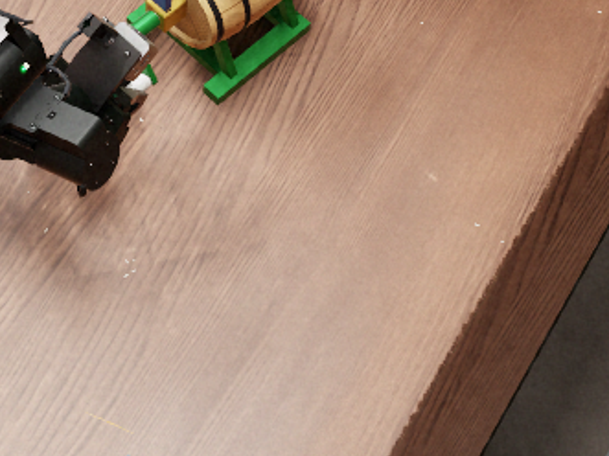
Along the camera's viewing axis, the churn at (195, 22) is 2.93 metres out.
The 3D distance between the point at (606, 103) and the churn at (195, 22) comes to 0.43 metres.
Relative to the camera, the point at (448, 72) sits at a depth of 3.04 metres.
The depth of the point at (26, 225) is 2.92 metres.
